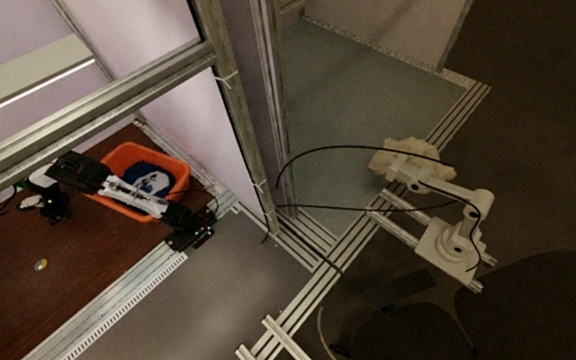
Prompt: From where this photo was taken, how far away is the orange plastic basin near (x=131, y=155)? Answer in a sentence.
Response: The depth at the orange plastic basin near (x=131, y=155) is 123.1 cm.

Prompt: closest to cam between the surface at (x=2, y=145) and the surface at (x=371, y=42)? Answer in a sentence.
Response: Between the surface at (x=2, y=145) and the surface at (x=371, y=42), the lens is nearest to the surface at (x=2, y=145).

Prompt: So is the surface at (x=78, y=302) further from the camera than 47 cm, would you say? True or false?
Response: True

